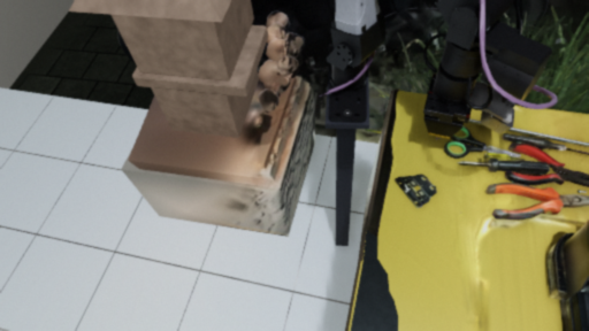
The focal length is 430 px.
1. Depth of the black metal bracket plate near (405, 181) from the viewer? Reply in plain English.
Estimated at 71.7 centimetres.
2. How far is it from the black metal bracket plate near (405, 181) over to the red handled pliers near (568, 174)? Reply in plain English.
Somewhere around 26.0 centimetres.
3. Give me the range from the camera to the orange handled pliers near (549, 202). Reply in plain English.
66.4 centimetres, roughly.
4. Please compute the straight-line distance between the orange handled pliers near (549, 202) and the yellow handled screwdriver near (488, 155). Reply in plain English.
They're about 11.6 centimetres apart.
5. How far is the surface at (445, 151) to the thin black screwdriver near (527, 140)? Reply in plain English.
Somewhere around 13.6 centimetres.
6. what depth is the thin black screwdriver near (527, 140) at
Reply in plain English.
Maybe 73.0 centimetres.
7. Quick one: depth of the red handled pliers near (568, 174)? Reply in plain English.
Roughly 69.5 centimetres.
